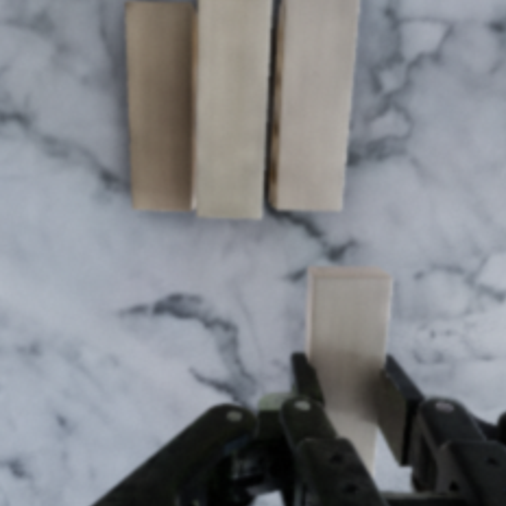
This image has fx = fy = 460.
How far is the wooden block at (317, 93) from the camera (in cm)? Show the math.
True span: about 2.5 cm
Edges: (277, 91), (350, 95)
Apparent span = sqrt((350 - 277)^2 + (95 - 91)^2) = 73 px
Distance from the camera = focal length * true span / apparent span = 460 * 2.5 / 73 = 15.8 cm
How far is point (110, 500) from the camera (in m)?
0.088
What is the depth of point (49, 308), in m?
0.220
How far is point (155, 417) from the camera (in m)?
0.237
